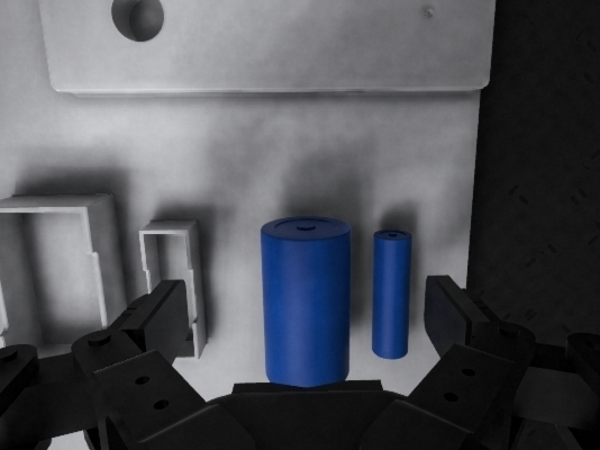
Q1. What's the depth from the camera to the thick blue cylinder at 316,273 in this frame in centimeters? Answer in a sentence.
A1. The depth of the thick blue cylinder at 316,273 is 14 centimetres.

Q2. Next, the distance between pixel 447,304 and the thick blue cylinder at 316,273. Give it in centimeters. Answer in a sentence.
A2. The segment joining pixel 447,304 and the thick blue cylinder at 316,273 has a length of 4 centimetres.

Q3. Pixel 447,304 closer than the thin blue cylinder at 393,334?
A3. yes

